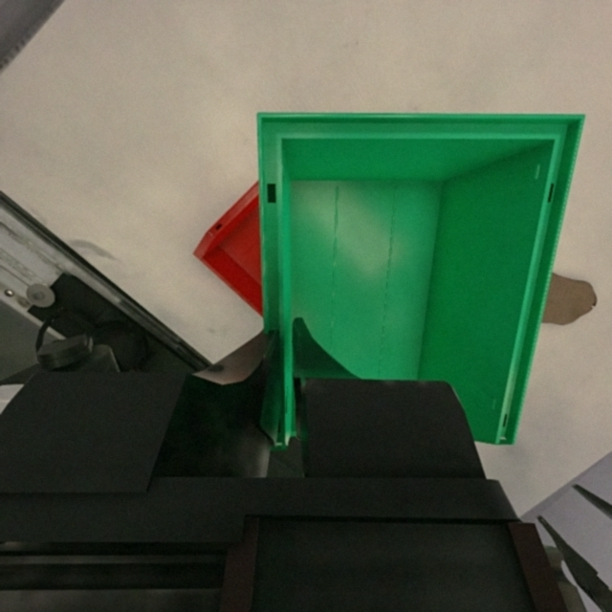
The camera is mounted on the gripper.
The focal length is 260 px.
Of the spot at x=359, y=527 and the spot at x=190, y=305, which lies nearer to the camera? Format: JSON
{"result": "spot at x=359, y=527"}

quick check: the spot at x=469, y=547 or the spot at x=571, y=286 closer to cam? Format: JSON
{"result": "spot at x=469, y=547"}

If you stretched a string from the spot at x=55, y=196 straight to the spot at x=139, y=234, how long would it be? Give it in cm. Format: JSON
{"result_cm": 8.8}

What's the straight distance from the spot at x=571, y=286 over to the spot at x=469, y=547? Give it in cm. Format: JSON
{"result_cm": 55.8}

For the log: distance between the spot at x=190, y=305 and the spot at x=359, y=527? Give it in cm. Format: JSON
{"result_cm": 35.6}

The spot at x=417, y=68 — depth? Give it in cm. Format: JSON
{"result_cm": 30.3}

